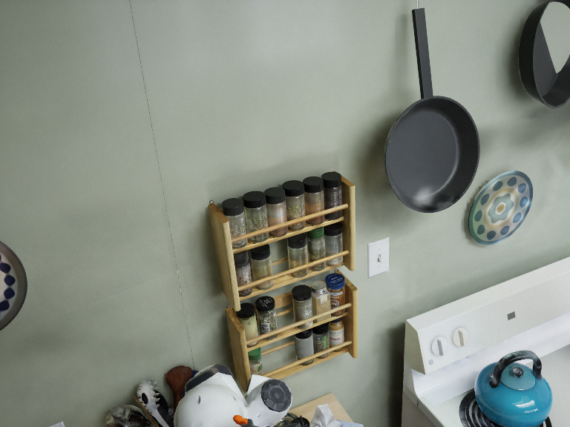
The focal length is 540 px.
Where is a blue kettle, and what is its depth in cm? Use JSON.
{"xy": [500, 406], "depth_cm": 141.9}
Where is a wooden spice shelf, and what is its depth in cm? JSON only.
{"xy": [242, 353], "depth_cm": 128.3}
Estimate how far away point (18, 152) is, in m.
0.981
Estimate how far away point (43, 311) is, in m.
1.129
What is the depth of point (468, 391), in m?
1.579
